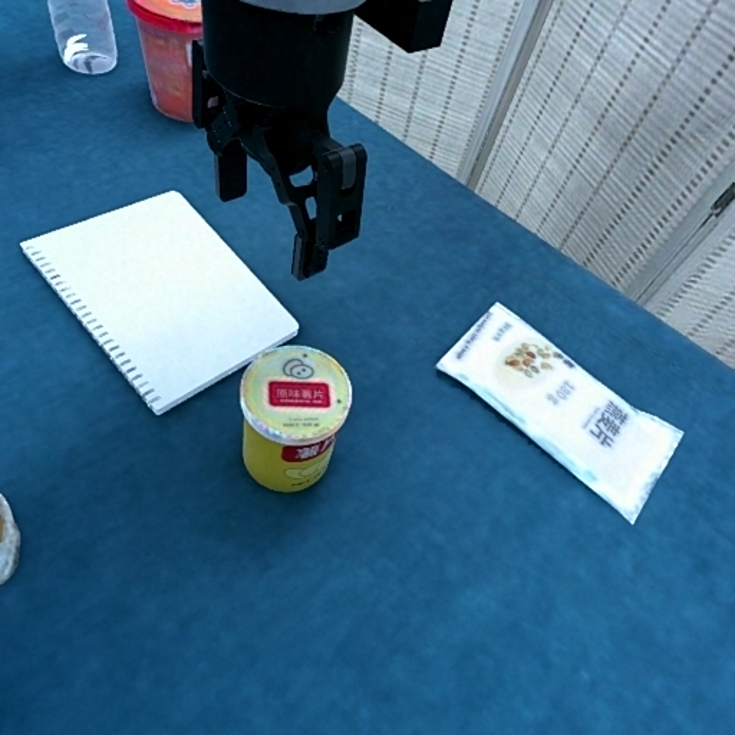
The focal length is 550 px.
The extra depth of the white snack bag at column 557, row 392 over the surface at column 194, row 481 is 9.7 centimeters.
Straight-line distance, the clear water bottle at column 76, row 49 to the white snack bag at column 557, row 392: 64.6 centimeters.
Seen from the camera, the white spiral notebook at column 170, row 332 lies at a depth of 45.1 centimeters.
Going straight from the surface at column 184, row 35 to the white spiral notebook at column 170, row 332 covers 32.4 centimeters.
